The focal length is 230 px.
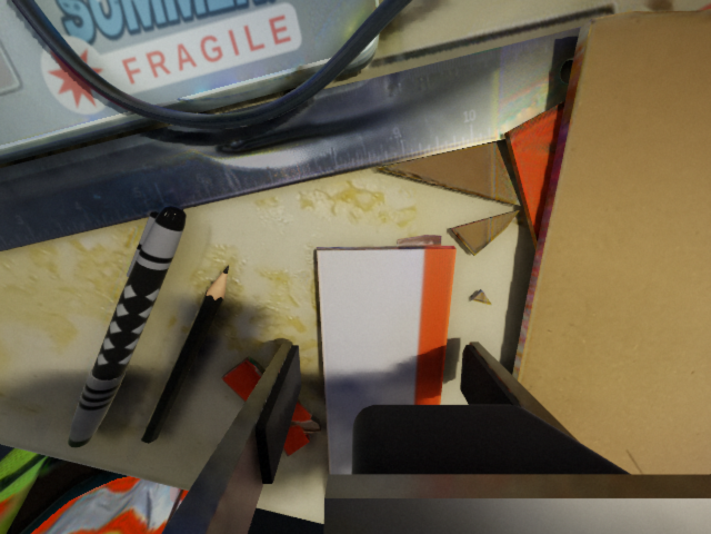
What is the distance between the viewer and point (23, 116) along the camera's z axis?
7.6 centimetres

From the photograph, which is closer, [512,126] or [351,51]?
[351,51]

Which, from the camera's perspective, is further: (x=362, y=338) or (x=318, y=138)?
(x=362, y=338)

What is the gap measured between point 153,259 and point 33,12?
0.07 metres

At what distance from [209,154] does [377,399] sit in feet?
0.43

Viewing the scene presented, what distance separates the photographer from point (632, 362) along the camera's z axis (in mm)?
106

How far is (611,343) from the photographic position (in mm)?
104

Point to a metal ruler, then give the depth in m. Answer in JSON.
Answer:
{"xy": [478, 111], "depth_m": 0.085}

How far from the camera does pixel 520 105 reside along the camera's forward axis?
0.09m

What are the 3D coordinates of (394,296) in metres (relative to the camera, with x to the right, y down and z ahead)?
(0.017, 0.013, 0.104)

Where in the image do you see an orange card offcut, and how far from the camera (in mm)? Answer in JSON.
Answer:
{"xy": [538, 144], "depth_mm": 86}

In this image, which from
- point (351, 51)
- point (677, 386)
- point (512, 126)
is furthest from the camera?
point (677, 386)

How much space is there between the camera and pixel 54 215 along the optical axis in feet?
0.31

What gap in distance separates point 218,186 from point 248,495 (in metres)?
0.10

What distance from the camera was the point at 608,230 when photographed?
9.0 cm

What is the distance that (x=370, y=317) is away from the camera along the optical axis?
4.20 inches

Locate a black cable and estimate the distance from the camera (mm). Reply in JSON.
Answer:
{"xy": [331, 70], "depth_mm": 67}

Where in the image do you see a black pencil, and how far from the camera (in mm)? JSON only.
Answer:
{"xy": [204, 323], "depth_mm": 104}

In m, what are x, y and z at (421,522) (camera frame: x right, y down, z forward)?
(0.004, 0.015, 0.014)

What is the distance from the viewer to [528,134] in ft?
0.28

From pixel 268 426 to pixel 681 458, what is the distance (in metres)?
0.21
